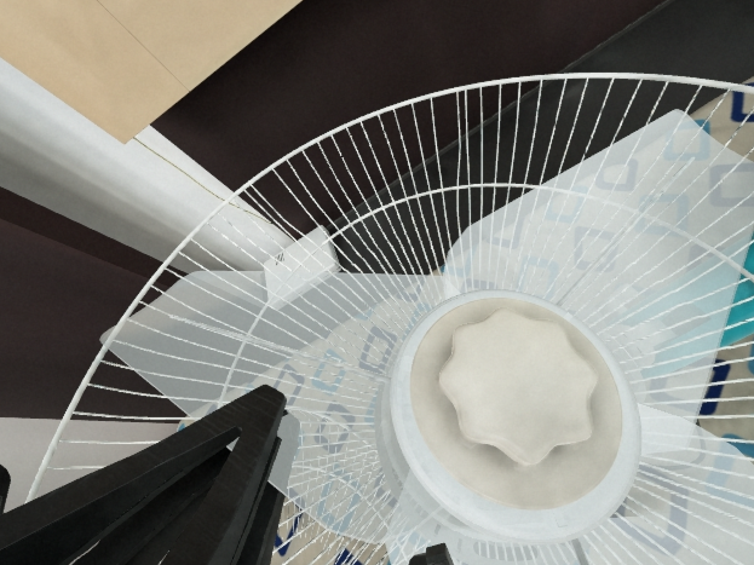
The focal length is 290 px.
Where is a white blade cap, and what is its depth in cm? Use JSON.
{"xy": [508, 397], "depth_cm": 6.7}
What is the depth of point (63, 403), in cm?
65.0
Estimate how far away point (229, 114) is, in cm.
44.1
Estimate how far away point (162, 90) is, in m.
0.320
